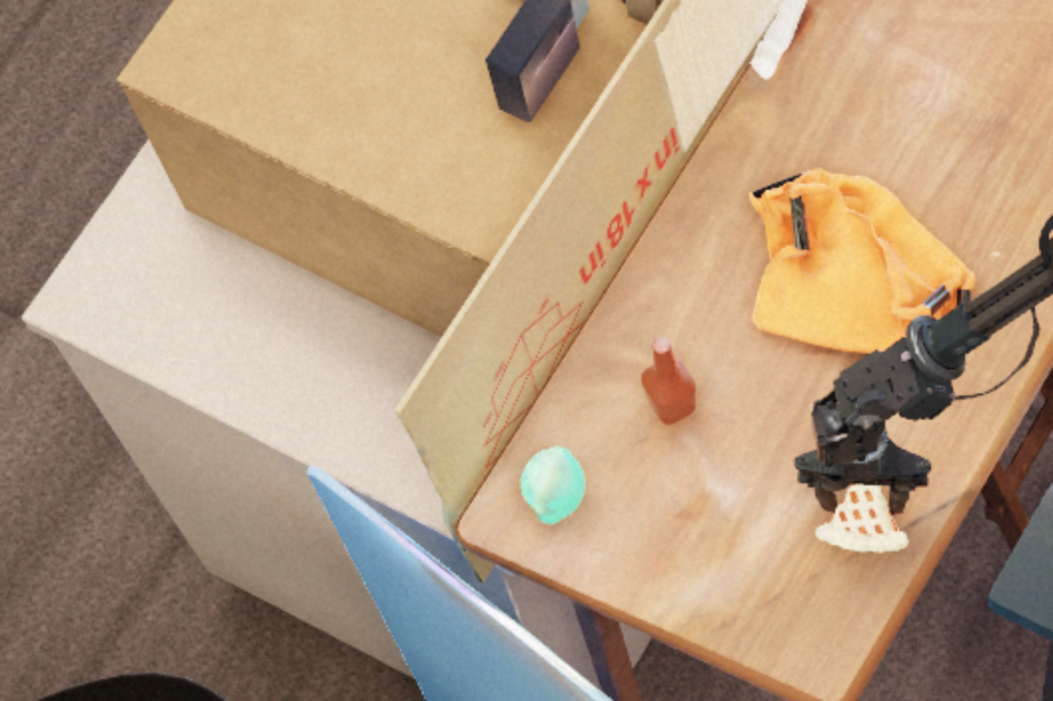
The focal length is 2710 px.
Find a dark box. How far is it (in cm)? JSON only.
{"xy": [530, 36], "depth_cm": 204.7}
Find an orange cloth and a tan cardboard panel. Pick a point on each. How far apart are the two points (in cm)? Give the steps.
Orange cloth: at (828, 254), depth ≈ 215.9 cm
Tan cardboard panel: at (460, 442), depth ≈ 205.2 cm
Offset across the image ≈ 31.7 cm
Depth offset = 215.9 − 205.2 = 10.7 cm
Distance = √(offset across the image² + depth offset²) = √(31.7² + 10.7²) = 33.5 cm
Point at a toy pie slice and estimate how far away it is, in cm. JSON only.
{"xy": [858, 522], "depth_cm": 205.7}
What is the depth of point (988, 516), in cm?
280.5
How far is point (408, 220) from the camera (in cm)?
207.4
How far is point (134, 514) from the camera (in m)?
2.92
